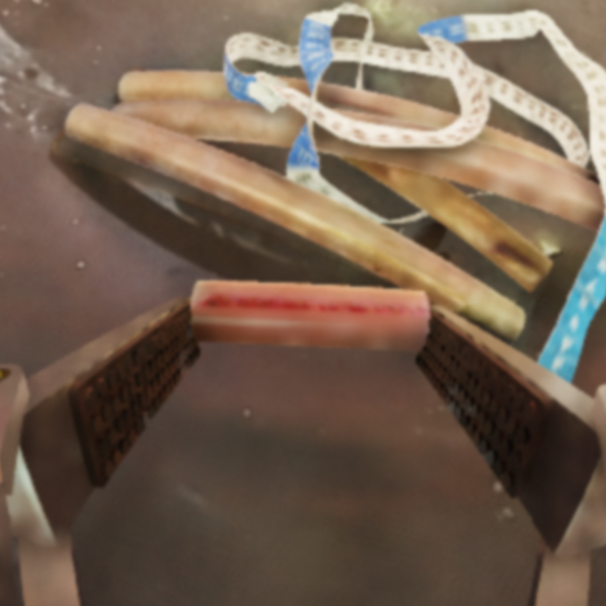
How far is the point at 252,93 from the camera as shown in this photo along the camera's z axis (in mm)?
137

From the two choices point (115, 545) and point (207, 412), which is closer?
point (115, 545)

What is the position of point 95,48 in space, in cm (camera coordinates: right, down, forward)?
(-12.1, -15.4, 16.9)

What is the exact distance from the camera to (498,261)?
17.1cm

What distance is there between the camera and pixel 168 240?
0.627 ft

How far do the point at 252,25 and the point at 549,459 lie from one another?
0.903ft

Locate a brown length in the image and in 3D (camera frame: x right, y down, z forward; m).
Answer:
[396,250], at (0.037, -0.022, 0.151)

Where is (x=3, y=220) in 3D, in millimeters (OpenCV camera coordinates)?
(-139, -43, 138)

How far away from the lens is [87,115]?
0.15m

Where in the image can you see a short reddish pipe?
(271,304)

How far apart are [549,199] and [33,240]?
0.22m

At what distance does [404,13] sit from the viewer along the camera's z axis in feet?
0.68

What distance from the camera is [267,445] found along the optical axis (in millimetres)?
145

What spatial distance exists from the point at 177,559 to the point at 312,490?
0.187 feet

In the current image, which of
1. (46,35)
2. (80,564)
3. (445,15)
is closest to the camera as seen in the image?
(80,564)

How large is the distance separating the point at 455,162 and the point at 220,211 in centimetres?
12.6

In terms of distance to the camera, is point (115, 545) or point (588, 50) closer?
point (115, 545)

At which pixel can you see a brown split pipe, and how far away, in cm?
(484, 228), 16.9 cm

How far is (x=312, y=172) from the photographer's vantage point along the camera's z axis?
0.17 meters

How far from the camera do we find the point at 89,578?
0.247ft
